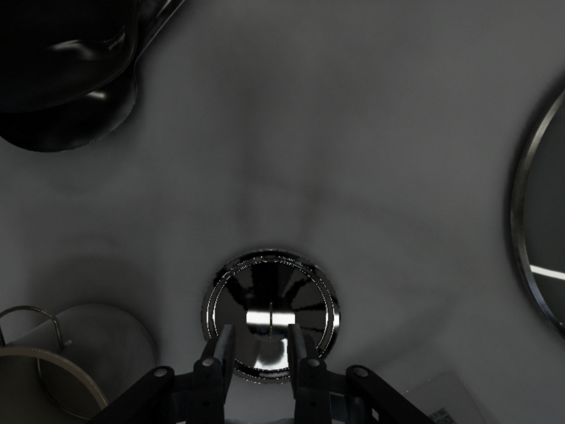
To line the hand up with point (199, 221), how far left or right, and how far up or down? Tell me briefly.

The offset is 4 centimetres left and 7 centimetres up.

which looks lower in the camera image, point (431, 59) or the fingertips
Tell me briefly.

The fingertips are lower in the camera image.

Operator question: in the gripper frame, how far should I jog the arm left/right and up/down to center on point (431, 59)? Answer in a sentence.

It's 12 centimetres right and 18 centimetres up in the gripper's frame.

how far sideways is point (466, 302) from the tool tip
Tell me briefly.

About 15 centimetres right.

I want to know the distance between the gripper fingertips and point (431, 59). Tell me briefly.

21 centimetres.

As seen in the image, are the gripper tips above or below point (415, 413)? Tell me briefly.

The gripper tips appear above point (415, 413) in the image.

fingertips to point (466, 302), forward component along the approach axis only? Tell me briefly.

Something like 3 centimetres.

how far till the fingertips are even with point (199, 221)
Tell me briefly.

Something like 3 centimetres.

